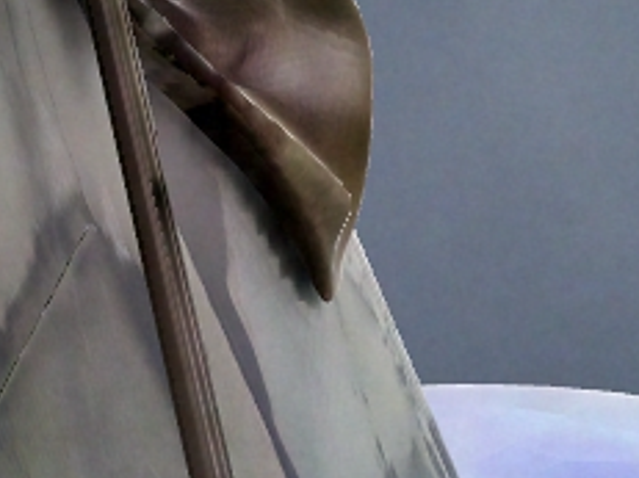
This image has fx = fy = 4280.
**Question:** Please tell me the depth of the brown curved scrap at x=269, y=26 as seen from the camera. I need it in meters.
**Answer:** 0.710

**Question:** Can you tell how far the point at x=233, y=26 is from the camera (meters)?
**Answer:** 0.700

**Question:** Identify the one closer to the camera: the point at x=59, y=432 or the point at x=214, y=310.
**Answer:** point at x=59, y=432

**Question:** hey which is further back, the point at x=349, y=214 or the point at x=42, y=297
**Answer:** point at x=349, y=214

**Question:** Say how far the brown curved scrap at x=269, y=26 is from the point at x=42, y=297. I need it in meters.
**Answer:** 0.143

